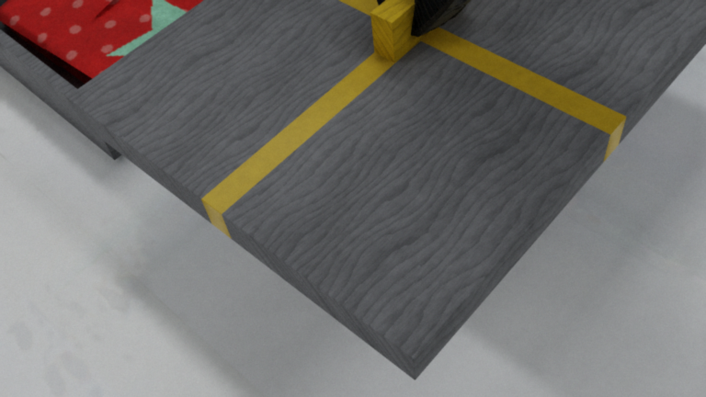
**Question:** Which is farther away in this picture, the surface at (644, 22) or the surface at (407, 362)?
**Answer:** The surface at (644, 22).

**Question:** Camera distance of the surface at (286, 49), in cm?
**Answer:** ~39 cm.

**Question:** How far into the scene is the surface at (675, 111), counting from the camera, in cm?
**Answer:** ~46 cm.

**Question:** depth of the surface at (700, 153)
Measure in cm.
**Answer:** ~44 cm.

**Question:** Estimate how far from the lens the surface at (295, 159) is. Measure in cm.
**Answer:** ~34 cm.

